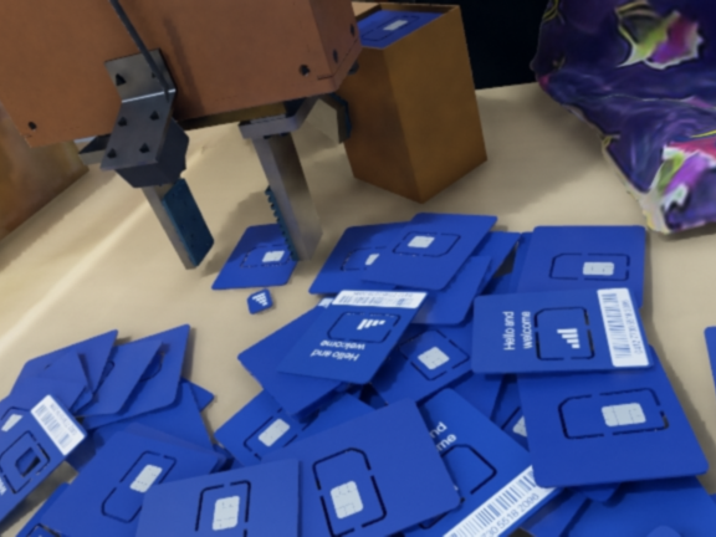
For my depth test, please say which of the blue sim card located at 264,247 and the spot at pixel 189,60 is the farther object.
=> the blue sim card located at 264,247
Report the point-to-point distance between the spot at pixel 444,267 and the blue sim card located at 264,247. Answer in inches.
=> 4.3 inches
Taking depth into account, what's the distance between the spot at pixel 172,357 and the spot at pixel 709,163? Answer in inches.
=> 9.2 inches
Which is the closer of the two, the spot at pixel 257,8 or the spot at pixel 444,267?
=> the spot at pixel 257,8
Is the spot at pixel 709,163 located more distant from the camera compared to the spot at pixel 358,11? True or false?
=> false
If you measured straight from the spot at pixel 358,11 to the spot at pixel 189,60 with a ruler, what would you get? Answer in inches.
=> 5.3 inches
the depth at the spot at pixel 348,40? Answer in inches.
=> 10.3 inches
